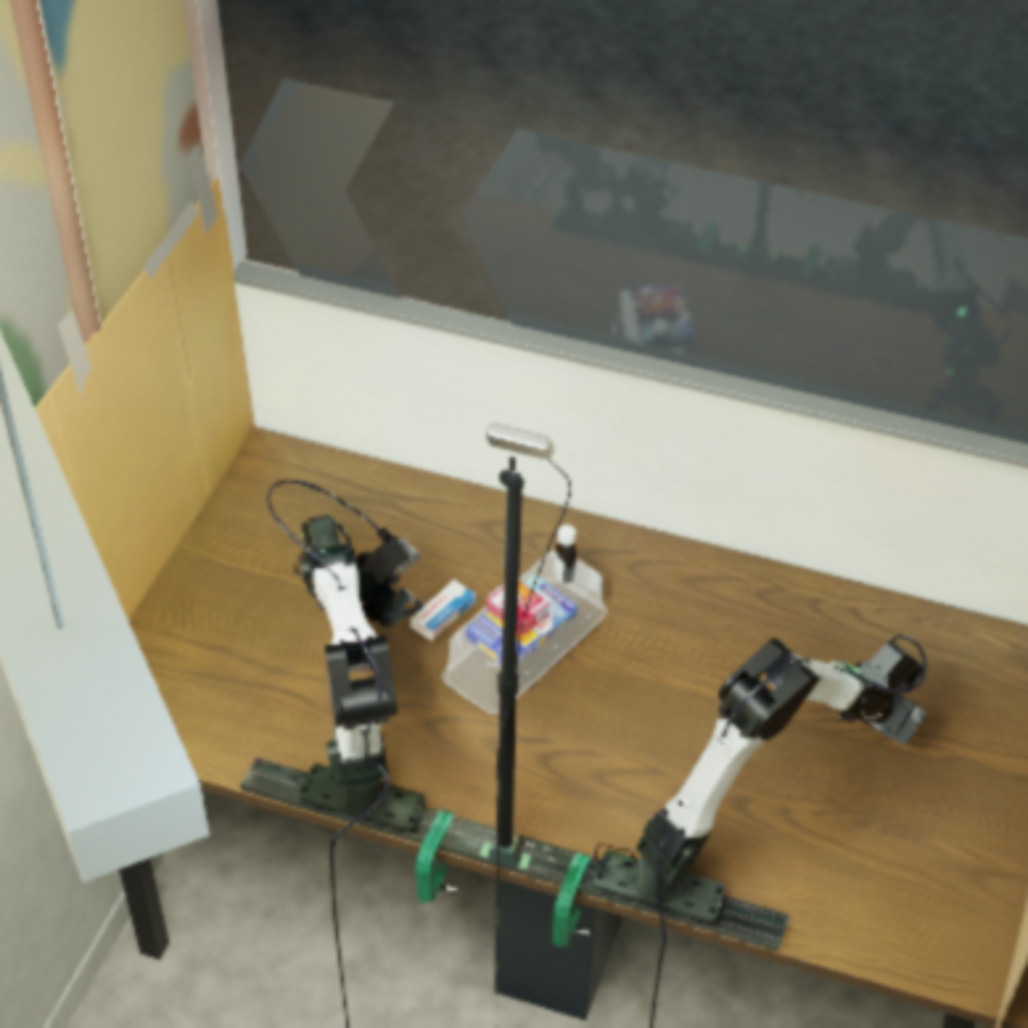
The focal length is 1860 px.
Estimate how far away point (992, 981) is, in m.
2.861
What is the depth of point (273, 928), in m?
3.728
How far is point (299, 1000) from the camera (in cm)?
361.9
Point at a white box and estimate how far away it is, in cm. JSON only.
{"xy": [440, 614], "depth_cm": 330.9}
